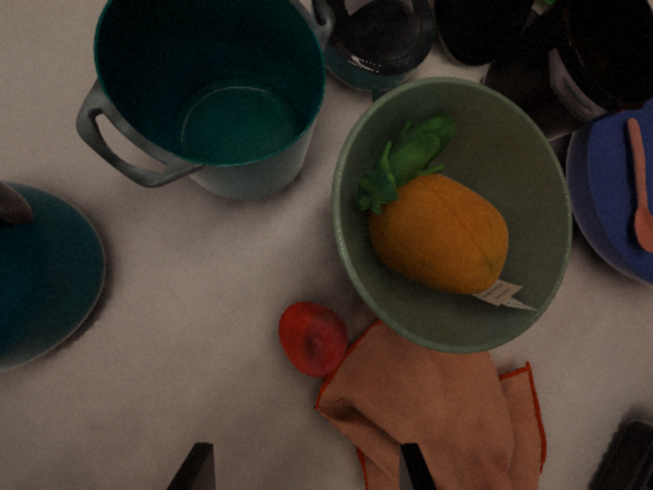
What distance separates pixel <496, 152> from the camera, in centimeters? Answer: ~17.7 centimeters
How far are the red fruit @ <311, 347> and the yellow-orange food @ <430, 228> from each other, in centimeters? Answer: ~10.8 centimeters
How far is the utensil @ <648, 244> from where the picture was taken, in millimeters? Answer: ~276 millimeters
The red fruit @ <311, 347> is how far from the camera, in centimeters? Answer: ~15.3 centimeters
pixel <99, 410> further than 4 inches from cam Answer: yes
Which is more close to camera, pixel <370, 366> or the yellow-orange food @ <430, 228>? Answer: the yellow-orange food @ <430, 228>
